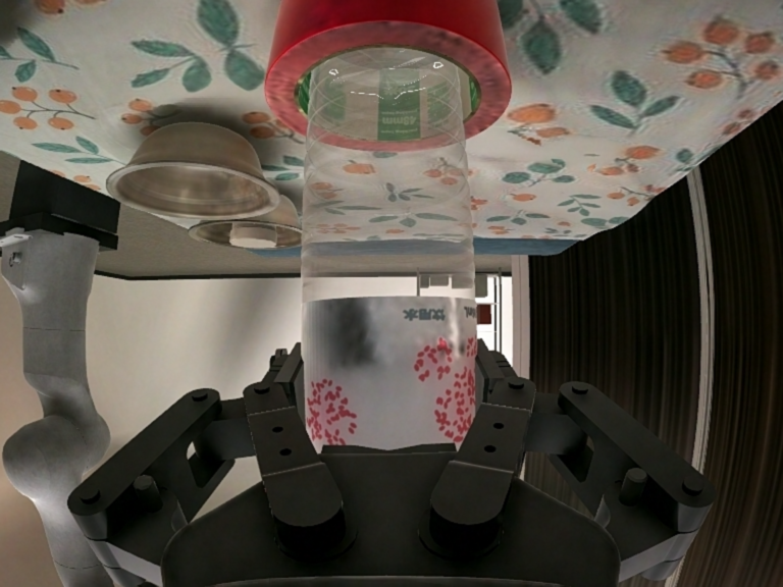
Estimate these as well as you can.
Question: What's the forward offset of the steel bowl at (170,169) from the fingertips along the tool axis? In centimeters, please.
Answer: About 17.0 centimeters.

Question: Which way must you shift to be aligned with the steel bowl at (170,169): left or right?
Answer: Should be left.

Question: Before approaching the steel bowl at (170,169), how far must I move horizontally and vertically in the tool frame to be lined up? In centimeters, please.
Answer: Go 18.5 centimeters to the left and 9.2 centimeters up.

